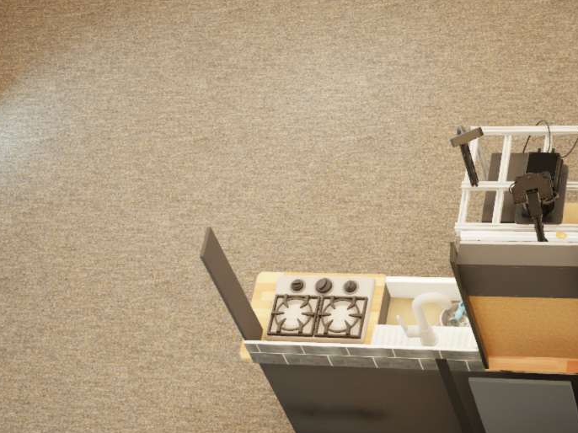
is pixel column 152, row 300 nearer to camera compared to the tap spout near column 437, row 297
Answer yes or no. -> no
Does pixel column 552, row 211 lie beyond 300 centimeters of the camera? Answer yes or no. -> yes
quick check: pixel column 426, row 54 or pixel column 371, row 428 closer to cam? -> pixel column 371, row 428
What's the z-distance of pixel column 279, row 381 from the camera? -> about 496 centimeters
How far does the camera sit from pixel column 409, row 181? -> about 575 centimeters
